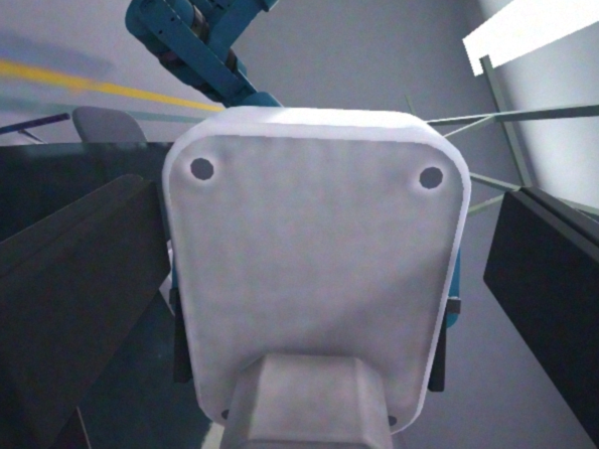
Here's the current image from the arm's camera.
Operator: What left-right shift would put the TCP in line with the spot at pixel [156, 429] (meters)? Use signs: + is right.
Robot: -0.169
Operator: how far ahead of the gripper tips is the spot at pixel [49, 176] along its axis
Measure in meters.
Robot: 0.267
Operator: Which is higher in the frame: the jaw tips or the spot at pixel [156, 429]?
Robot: the jaw tips
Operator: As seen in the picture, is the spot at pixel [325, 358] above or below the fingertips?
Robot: below
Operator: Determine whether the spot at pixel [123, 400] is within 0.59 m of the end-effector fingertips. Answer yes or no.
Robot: yes
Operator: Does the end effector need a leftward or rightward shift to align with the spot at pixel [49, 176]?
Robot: left
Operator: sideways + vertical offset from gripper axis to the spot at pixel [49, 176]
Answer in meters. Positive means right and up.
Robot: -0.277, -0.081
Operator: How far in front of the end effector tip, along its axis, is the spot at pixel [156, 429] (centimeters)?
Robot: 16.5
